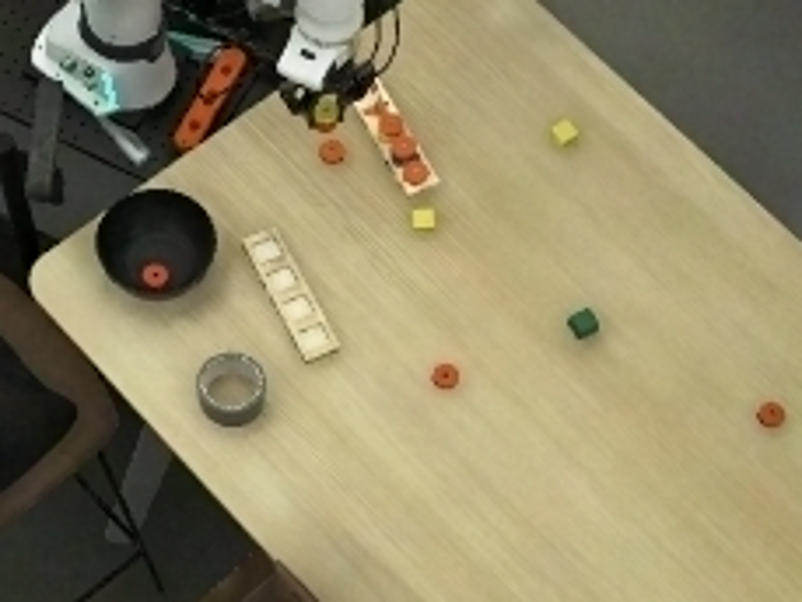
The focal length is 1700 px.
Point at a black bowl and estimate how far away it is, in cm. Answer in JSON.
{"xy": [173, 239], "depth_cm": 245.6}
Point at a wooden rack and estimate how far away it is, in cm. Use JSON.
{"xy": [313, 334], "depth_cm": 240.5}
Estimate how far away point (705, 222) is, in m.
2.50
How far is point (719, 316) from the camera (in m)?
2.45
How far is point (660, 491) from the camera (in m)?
2.34
